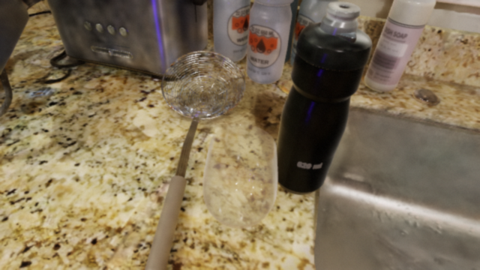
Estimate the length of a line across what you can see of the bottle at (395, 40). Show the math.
Actual size ≈ 6.2 cm
Opposite edges: (381, 33), (413, 49)
Size in pixels = √((413 - 381)² + (49 - 33)²) = 36 px
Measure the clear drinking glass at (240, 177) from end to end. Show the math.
Actual size ≈ 11.0 cm
Opposite edges: (240, 124), (240, 228)
Size in pixels = 228 - 124 = 104 px
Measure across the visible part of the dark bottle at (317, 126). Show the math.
Actual size ≈ 6.8 cm
Opposite edges: (280, 118), (343, 133)
Size in pixels = √((343 - 280)² + (133 - 118)²) = 65 px
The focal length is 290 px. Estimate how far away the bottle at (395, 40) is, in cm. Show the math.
Depth = focal length · actual size / size in pixels = 290 · 6.2 / 36 = 49.9 cm
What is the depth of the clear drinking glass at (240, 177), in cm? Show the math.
Depth = focal length · actual size / size in pixels = 290 · 11.0 / 104 = 30.7 cm
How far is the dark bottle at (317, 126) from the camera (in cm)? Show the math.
Depth = focal length · actual size / size in pixels = 290 · 6.8 / 65 = 30.3 cm
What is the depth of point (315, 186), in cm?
35.9
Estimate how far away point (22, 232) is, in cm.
32.2
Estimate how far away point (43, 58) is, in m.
0.60
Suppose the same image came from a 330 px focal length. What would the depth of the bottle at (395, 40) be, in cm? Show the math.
Depth = focal length · actual size / size in pixels = 330 · 6.2 / 36 = 56.8 cm
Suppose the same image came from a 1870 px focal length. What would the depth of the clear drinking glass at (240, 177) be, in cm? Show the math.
Depth = focal length · actual size / size in pixels = 1870 · 11.0 / 104 = 197.8 cm
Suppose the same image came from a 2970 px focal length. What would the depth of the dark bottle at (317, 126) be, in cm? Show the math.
Depth = focal length · actual size / size in pixels = 2970 · 6.8 / 65 = 310.7 cm
